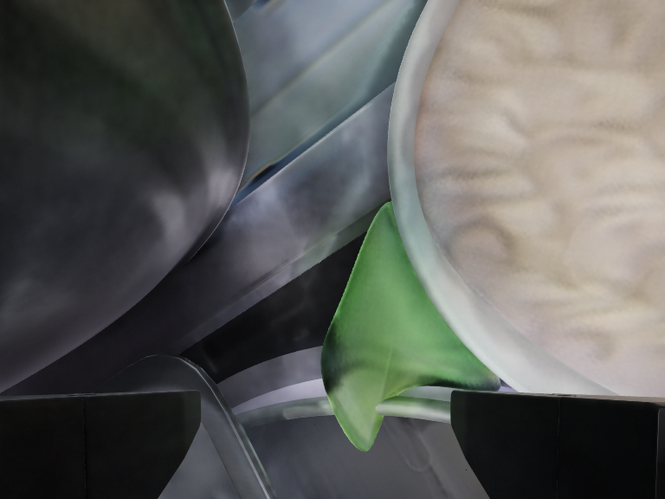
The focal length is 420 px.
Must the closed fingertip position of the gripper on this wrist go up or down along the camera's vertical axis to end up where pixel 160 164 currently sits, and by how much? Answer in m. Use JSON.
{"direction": "up", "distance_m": 0.074}

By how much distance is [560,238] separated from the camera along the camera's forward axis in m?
0.17

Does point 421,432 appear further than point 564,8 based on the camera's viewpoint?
Yes

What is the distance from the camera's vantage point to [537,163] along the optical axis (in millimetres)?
172

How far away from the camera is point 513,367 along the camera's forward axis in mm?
182

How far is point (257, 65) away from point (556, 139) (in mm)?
128

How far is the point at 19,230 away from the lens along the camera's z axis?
114 millimetres

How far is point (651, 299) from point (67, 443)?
18.8 centimetres

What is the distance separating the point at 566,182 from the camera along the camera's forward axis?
168mm

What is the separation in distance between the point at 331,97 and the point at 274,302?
133mm

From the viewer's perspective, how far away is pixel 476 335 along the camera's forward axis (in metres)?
0.19

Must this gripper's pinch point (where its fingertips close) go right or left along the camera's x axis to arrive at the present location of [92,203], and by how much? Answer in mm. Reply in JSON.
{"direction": "left", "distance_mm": 70}

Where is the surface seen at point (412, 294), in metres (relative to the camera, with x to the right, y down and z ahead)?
(0.037, 0.021, 0.196)

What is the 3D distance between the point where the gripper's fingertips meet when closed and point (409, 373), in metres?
0.08

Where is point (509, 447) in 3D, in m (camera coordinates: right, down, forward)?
(0.038, 0.042, 0.090)

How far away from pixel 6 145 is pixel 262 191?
18.1 cm

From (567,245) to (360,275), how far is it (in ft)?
0.29

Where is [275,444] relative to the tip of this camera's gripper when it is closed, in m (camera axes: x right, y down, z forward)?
(-0.066, 0.187, 0.377)

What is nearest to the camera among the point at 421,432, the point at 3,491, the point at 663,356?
the point at 3,491

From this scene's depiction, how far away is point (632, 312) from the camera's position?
162 mm

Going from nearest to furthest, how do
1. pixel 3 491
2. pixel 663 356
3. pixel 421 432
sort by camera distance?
pixel 3 491
pixel 663 356
pixel 421 432

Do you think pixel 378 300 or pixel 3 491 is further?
pixel 378 300

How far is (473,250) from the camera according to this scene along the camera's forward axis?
18.5 centimetres

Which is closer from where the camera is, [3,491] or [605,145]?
[3,491]

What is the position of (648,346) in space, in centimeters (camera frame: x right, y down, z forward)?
(12.1, 3.7, 16.1)

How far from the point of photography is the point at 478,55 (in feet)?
0.60

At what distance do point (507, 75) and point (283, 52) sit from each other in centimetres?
9.6
